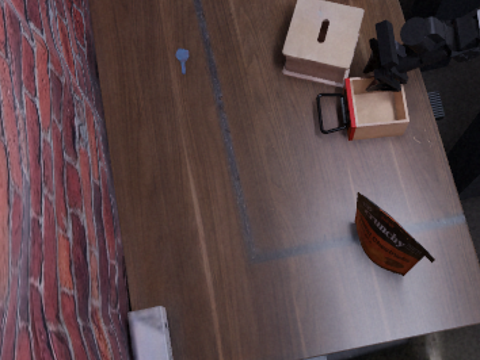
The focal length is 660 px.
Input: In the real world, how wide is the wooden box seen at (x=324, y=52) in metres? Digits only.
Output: 0.15
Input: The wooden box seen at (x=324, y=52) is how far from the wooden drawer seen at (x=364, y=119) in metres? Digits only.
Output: 0.18
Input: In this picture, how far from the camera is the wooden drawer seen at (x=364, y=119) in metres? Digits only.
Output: 1.48
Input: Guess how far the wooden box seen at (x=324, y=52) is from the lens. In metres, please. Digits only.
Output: 1.42
